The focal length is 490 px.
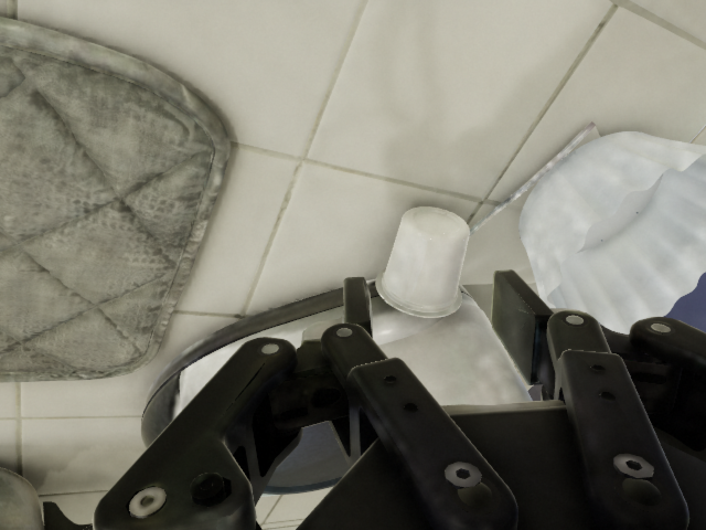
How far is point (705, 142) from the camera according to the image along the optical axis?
0.29m

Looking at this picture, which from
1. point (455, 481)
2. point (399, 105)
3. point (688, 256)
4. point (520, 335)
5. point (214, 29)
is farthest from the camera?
point (688, 256)

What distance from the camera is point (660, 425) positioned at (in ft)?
0.40

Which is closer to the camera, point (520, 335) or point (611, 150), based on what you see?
point (520, 335)

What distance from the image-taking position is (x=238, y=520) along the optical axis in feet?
0.25

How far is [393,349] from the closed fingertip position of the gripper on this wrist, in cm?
10.5

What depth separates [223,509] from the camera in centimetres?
7.5

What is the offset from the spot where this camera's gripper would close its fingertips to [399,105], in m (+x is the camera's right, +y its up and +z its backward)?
(-0.005, 0.083, -0.050)

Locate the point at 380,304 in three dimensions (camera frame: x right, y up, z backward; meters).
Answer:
(0.015, -0.022, -0.283)

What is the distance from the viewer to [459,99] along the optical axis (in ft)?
0.75

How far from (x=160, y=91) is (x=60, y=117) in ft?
0.13

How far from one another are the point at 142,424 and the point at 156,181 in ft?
0.57

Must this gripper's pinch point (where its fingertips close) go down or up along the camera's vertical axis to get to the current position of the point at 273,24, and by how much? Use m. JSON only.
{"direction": "up", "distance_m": 0.102}

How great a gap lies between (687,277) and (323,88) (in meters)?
0.25

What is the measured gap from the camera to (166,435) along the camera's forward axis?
3.58 inches

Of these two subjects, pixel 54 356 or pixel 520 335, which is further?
pixel 54 356

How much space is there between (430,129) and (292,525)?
1.643ft

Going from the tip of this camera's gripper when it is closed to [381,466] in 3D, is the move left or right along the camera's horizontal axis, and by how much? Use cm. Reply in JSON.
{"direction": "left", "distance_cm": 2.1}

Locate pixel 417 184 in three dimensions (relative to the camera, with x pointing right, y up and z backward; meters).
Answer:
(0.034, 0.042, -0.260)

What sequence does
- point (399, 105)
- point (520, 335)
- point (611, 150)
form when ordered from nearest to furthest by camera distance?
point (520, 335) < point (399, 105) < point (611, 150)

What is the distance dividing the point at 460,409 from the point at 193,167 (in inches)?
6.27

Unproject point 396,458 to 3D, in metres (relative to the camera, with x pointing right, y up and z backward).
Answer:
(0.007, -0.032, -0.082)

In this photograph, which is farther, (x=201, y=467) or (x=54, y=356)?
(x=54, y=356)

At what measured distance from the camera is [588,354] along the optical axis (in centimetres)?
10.2

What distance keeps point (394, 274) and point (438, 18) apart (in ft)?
0.40

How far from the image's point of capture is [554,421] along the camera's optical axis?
3.69 inches

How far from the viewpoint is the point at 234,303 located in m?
0.29
